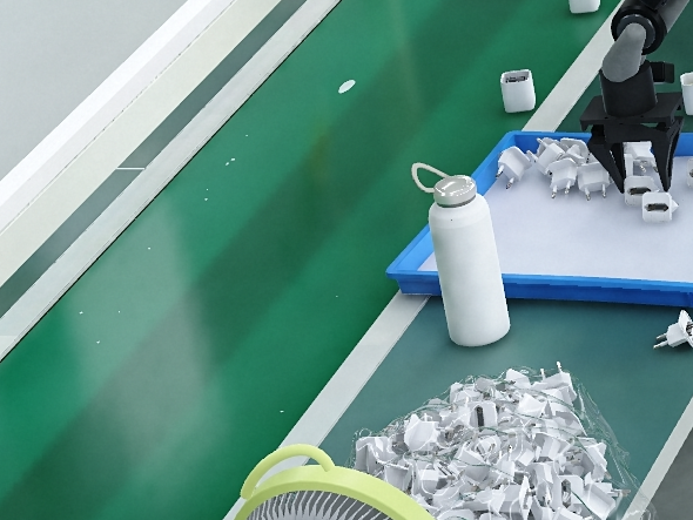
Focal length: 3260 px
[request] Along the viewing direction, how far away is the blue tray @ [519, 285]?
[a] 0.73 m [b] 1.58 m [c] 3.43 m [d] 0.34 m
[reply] c
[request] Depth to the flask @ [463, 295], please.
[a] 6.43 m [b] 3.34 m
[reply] b
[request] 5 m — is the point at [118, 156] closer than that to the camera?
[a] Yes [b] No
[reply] a
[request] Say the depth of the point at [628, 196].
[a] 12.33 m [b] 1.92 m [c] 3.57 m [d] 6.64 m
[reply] c
